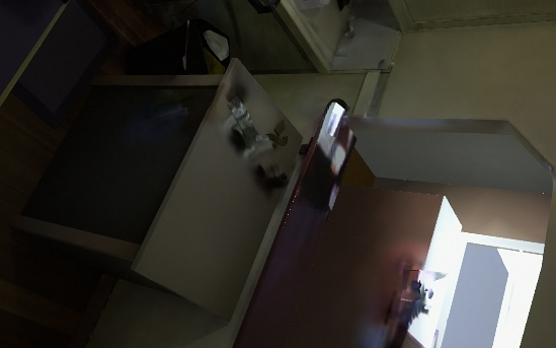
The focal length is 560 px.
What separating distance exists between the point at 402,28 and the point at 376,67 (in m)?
0.23

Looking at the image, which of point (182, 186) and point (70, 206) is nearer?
point (182, 186)

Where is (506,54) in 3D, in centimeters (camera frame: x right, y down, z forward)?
(99.5, -52.0, 247.7)

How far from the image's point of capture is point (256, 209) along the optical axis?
2.54 m

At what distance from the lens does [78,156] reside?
2.60 m

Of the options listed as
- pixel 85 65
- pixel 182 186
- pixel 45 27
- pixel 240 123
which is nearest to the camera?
pixel 45 27

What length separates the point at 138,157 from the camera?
7.849ft

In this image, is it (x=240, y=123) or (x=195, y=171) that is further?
(x=240, y=123)

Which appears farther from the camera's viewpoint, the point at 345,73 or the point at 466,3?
the point at 345,73

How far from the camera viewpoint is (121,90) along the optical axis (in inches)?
106.90

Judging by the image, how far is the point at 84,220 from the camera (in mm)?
2347

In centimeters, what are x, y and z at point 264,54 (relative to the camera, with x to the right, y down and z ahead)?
(-7.0, -63.4, 299.0)

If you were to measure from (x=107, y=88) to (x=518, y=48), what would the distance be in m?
1.91

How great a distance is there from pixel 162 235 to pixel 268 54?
1298 mm

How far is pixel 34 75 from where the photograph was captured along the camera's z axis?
258.8cm

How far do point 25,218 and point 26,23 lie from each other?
1208mm

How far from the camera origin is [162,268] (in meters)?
2.10

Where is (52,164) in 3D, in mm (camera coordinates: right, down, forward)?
(-1082, -44, 2675)

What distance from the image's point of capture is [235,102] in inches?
92.21

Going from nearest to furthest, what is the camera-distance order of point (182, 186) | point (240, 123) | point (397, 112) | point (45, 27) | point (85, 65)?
point (45, 27)
point (182, 186)
point (240, 123)
point (397, 112)
point (85, 65)

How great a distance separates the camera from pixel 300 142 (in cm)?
277.9

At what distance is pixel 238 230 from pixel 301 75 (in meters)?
1.02

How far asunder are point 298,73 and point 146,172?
112.7 cm
